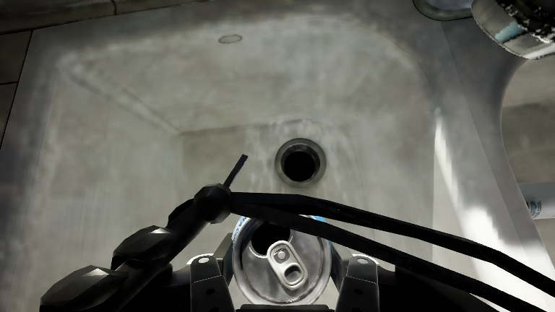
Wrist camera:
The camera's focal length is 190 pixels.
- Verify: the spot at pixel 199,119 has smaller depth from the camera than the spot at pixel 321,59. Answer yes or no.
- No
- So how far away from us is the spot at pixel 140,176 in this picture?
- 31.8 centimeters
- Based on this photo, what's the distance between the spot at pixel 493,58 and the spot at pixel 146,48?
- 36.5 centimeters
- How far would I have to move to get from the spot at pixel 199,119 to the spot at pixel 202,58 in a straight line?
- 16.9 centimeters
- which of the spot at pixel 522,104 and the spot at pixel 202,58 does the camera see from farther away
- The spot at pixel 522,104
- What distance separates the spot at pixel 493,58 from the camera?
- 18.5 centimeters
